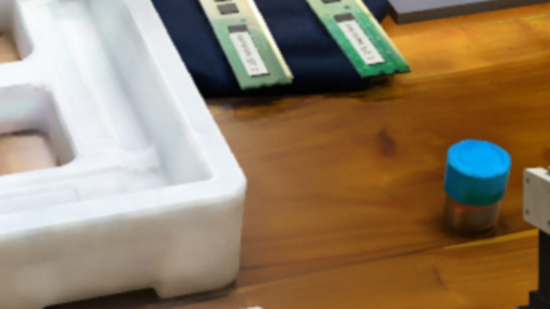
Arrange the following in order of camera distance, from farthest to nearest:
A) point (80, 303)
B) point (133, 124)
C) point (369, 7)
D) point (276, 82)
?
point (369, 7) → point (276, 82) → point (133, 124) → point (80, 303)

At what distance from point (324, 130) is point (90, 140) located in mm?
131

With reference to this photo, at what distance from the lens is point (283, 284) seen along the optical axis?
2.157 feet

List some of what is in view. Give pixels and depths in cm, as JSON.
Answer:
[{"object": "ram stick", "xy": [332, 0], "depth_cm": 82.3}, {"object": "blue capped small bottle", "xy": [480, 220], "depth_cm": 68.2}]

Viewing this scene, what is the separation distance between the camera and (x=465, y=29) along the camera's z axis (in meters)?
0.844

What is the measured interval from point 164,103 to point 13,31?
0.163 m

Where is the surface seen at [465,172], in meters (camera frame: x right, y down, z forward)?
(0.087, 0.008, 0.667)

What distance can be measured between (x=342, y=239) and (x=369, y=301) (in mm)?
44

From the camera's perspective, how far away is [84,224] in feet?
1.973

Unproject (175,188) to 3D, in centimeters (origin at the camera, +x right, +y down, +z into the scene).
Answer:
(-4.2, 1.4, 62.0)

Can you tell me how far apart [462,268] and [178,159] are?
14.0cm

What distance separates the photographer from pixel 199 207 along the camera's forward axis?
0.616 metres

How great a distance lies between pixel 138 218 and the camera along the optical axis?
1.998 feet

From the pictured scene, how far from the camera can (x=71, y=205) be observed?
1.993 feet

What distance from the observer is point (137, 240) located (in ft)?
2.023

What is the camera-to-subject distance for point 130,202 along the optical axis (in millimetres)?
611

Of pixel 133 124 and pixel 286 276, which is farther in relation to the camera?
pixel 133 124

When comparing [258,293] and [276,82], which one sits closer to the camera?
[258,293]
